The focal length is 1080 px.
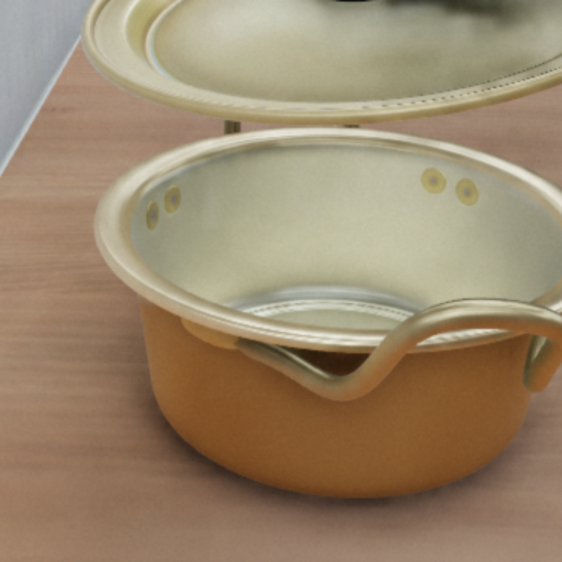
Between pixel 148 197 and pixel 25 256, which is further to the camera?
pixel 25 256

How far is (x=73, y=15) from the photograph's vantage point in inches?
30.26

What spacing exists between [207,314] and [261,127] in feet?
1.15

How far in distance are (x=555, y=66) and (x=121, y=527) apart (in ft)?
0.59

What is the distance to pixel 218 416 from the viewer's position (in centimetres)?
32.9

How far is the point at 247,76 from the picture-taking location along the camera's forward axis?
284mm

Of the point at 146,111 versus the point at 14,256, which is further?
the point at 146,111

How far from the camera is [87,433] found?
14.25 inches

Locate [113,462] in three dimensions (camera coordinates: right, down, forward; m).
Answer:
(-0.054, 0.057, 0.349)

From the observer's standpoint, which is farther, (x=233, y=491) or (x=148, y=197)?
(x=148, y=197)

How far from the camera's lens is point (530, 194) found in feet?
1.26

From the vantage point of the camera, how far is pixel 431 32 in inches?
11.20

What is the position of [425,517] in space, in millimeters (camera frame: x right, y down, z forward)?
(43, 71, 333)

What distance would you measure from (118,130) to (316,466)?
1.117ft

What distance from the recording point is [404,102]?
254 millimetres

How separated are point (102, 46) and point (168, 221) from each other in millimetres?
101

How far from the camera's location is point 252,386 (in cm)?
31.5
